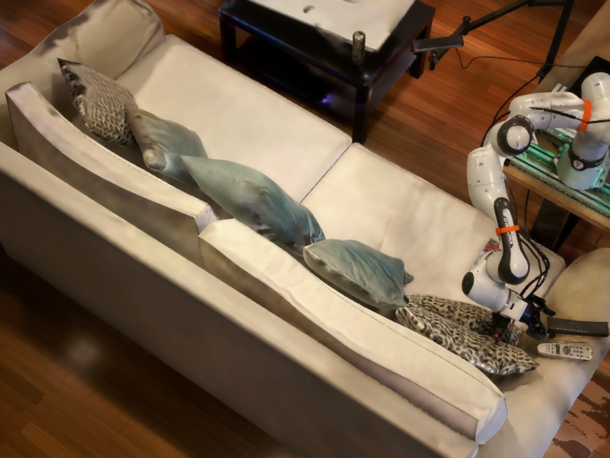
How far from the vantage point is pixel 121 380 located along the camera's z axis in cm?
345.2

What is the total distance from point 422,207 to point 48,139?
134.9cm

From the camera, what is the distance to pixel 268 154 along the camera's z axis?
135.59 inches

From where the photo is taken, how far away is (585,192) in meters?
3.015

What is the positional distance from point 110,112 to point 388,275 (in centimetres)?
116.2

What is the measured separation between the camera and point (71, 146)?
3036mm

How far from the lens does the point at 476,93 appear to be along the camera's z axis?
168.88 inches

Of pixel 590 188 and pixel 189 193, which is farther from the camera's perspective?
pixel 189 193

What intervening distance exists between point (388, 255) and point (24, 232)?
53.36 inches

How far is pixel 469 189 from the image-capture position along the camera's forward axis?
2747mm

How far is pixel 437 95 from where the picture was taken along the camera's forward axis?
427.8 centimetres

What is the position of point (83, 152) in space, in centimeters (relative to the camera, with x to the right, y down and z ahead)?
(-74.9, -25.9, 302.2)

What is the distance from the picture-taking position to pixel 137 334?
3.396 meters

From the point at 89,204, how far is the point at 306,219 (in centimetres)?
74.3

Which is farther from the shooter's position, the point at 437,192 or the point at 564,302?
the point at 437,192

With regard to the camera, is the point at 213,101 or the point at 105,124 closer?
the point at 105,124

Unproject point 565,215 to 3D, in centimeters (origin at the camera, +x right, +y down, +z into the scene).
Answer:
(90.3, -4.5, 310.9)
